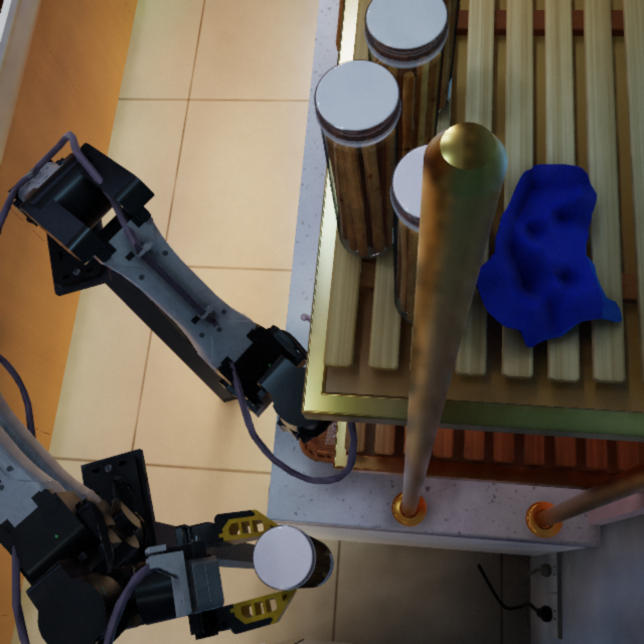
From the viewpoint of this photo, the blue cloth at (542, 262) is 0.601 meters away.
Looking at the point at (43, 602) and the point at (252, 193), the one further back is the point at (252, 193).
Measured from the camera, the closer of the point at (344, 283) and the point at (308, 189) is the point at (344, 283).
The camera is separated from the point at (278, 205) by 2.259 meters.
